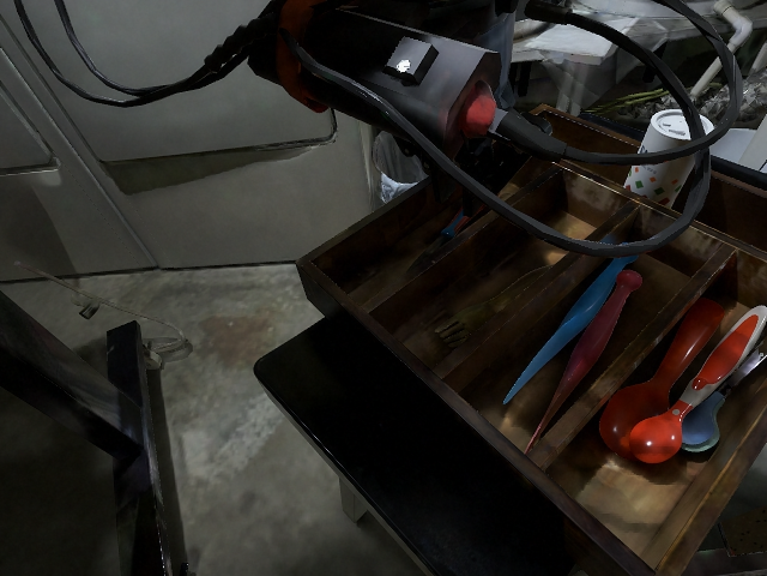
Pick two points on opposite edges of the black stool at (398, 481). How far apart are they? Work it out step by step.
True size ≈ 6.6 cm
Edges: (369, 511), (445, 434)
Apparent size = √((445 − 369)² + (511 − 434)²) = 108 px
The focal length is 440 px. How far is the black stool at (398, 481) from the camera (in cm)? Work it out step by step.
Distance from the camera = focal length × true size ÷ apparent size = 440 × 6.6 ÷ 108 = 26.9 cm
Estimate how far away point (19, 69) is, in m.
0.900
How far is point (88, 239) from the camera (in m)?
1.270
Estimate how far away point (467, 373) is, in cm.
29.6
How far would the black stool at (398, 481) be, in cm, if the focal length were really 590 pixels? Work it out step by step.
Distance from the camera = focal length × true size ÷ apparent size = 590 × 6.6 ÷ 108 = 36.1 cm
